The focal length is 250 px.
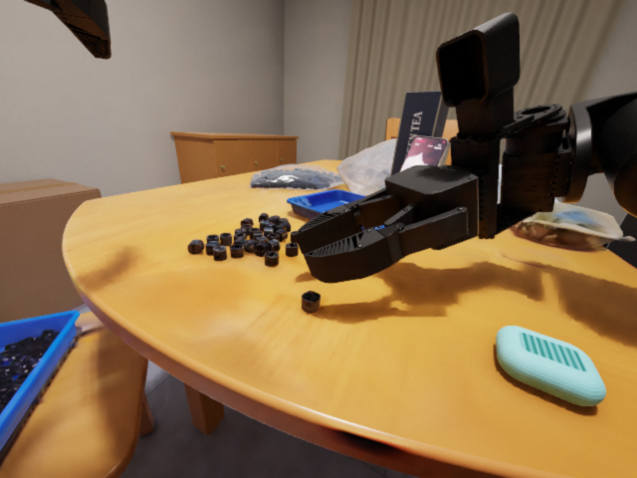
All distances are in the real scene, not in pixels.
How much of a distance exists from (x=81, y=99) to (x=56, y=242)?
0.893m

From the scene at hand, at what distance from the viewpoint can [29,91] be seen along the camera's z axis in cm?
122.0

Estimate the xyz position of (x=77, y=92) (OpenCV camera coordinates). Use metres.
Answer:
(-1.366, -0.832, 1.378)

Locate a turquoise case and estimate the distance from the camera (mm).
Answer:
[544,357], 160 mm

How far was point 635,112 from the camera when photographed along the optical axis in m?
0.212

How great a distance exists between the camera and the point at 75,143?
55.85 inches

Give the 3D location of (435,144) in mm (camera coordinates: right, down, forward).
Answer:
(251, -202, 531)

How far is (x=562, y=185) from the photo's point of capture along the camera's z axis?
22.4cm

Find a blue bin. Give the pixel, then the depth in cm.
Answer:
[2,337], 49.8 cm

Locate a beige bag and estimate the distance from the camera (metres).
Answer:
[595,227], 0.400 metres

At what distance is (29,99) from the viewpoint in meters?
1.226

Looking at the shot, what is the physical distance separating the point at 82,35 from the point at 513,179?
39.2cm

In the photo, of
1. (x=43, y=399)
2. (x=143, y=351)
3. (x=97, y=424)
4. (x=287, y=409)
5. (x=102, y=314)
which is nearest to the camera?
(x=287, y=409)

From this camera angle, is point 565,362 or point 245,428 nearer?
point 565,362

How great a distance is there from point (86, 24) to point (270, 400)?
0.290m

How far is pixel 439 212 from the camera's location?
19.8 centimetres

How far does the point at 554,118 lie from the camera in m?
0.209

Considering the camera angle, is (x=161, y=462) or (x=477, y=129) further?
(x=161, y=462)

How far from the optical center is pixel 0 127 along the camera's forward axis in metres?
1.165

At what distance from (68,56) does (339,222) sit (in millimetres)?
1994
